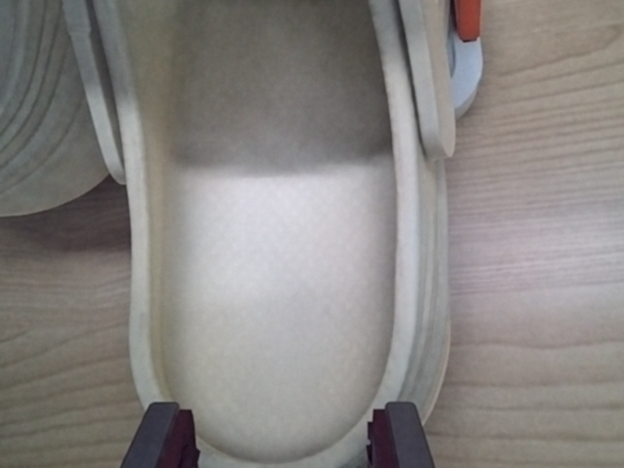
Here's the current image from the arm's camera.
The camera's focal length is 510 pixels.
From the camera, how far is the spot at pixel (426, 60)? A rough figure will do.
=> 11 centimetres
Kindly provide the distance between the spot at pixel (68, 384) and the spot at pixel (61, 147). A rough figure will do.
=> 9 centimetres
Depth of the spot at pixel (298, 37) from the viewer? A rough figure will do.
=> 17 centimetres
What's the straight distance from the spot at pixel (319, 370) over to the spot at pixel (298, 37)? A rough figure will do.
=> 11 centimetres
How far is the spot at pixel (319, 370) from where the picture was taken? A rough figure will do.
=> 14 centimetres
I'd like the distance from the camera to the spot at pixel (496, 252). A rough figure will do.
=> 18 centimetres
